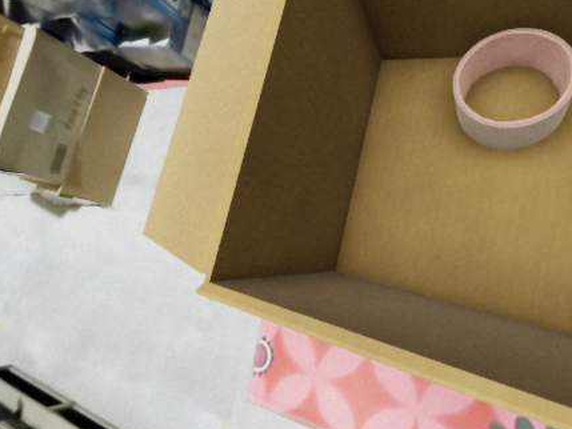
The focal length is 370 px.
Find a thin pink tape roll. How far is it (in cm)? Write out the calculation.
Pixel: (554, 49)
Edges: (516, 27), (516, 147)
Span in pixels = 147 - 27 = 120 px
Real span ≈ 9.5 cm
Distance = focal length * real span / span in pixels = 370 * 9.5 / 120 = 29.3 cm
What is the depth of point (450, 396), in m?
0.301
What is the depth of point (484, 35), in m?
0.325
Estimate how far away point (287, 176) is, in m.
0.260
